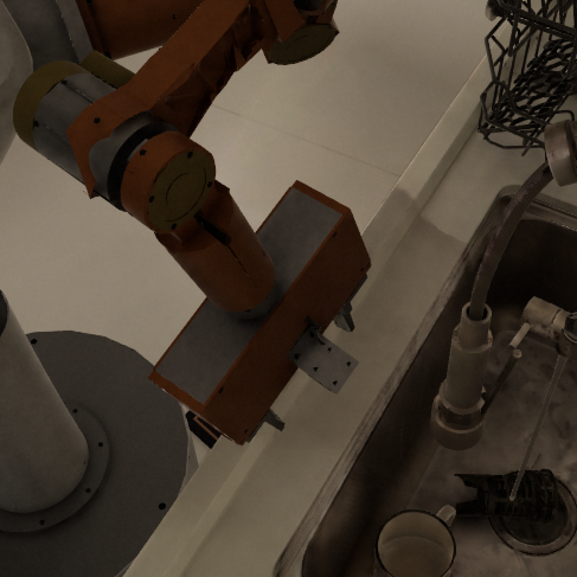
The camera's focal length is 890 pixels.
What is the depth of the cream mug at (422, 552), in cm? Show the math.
True span ≈ 9.5 cm
Endpoints: (374, 552), (456, 552)
Apparent span = 456 - 374 = 82 px
Depth = focal length × true span / apparent span = 890 × 9.5 / 82 = 103.1 cm
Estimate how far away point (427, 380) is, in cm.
114.0
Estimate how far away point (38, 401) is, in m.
1.313
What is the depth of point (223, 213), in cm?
44.9
